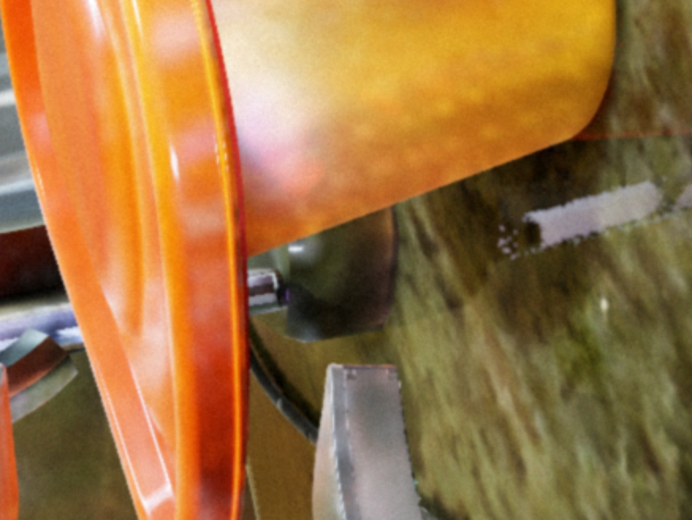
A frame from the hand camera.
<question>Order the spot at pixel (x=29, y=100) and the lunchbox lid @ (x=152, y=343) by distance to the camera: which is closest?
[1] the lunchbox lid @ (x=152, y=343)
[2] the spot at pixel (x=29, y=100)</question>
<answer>[1]</answer>
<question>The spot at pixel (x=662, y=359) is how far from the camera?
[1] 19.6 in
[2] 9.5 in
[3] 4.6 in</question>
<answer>[2]</answer>
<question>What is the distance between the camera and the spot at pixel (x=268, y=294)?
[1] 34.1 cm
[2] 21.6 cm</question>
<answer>[1]</answer>
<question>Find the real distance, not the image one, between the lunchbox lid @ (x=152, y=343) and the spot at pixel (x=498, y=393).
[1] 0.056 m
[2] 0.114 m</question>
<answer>[2]</answer>
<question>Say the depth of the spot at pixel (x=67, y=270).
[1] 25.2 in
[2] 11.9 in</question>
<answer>[2]</answer>
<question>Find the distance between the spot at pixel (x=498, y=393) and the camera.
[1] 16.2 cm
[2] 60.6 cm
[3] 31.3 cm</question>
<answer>[3]</answer>
